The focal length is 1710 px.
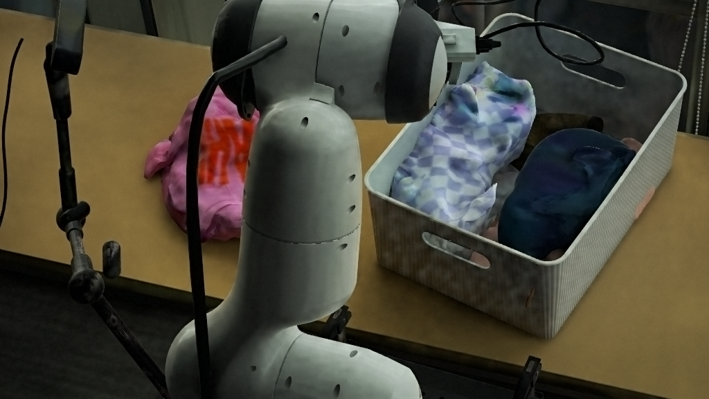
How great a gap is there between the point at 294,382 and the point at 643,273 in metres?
0.781

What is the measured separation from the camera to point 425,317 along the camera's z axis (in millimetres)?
2222

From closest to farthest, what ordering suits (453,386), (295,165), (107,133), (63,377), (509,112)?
(295,165), (453,386), (509,112), (107,133), (63,377)

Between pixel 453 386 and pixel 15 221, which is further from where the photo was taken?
pixel 15 221

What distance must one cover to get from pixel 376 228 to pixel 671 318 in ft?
1.303

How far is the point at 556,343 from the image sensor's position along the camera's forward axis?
7.149 feet

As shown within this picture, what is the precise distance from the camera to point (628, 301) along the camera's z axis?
2.217 metres

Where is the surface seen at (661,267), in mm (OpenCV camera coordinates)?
(405, 90, 2251)

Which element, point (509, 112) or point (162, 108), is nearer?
point (509, 112)

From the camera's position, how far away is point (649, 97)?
7.615ft

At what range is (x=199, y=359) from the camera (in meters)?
1.597

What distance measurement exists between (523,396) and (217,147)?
0.590 m

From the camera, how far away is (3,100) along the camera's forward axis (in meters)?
2.554

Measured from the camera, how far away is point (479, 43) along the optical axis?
6.656 feet

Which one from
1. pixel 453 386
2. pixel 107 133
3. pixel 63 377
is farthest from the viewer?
pixel 63 377

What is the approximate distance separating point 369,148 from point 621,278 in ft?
1.377

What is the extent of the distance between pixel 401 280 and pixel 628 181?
0.326m

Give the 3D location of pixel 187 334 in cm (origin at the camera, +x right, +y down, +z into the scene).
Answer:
(-16.1, 13.0, 164.9)

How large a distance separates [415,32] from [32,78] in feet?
3.876

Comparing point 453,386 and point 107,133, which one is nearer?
point 453,386

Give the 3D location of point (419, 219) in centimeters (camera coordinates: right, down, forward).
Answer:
(8.2, 2.5, 214.7)

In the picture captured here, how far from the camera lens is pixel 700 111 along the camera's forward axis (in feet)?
7.971

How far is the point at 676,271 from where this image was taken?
7.365 feet
